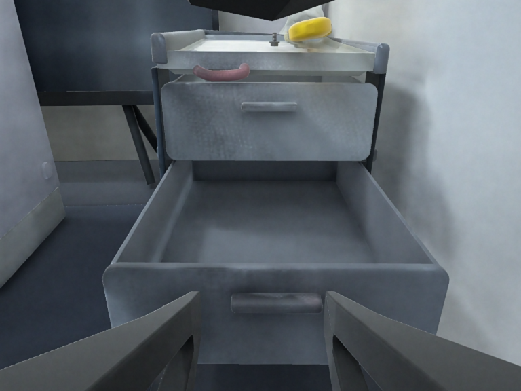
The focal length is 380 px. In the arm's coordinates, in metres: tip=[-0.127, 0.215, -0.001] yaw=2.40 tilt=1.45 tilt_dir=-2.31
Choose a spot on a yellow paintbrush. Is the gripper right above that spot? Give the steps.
Yellow paintbrush: pixel (311, 30)
Where the gripper would land: below the image
Gap right in the image: about 0.021 m
Gap up in the image: about 0.082 m
Image right, in the arm's axes = (cos(yaw), sin(yaw)) = (cos(2.40), sin(2.40)) = (-0.737, 0.675)
Image up, in the arm's axes = (-sin(yaw), cos(yaw)) = (-0.675, -0.737)
Move = gap right * image right + gap up * image up = 0.021 * (-0.737, 0.675) + 0.082 * (-0.675, -0.737) = (-0.071, -0.046) m
Target = tip + move = (-0.127, 0.215) + (-0.071, -0.046) = (-0.198, 0.169) m
Distance to move = sqrt((-0.071)^2 + (-0.046)^2) = 0.085 m
Lined up (within 0.02 m)? 0.085 >= 0.02, so no
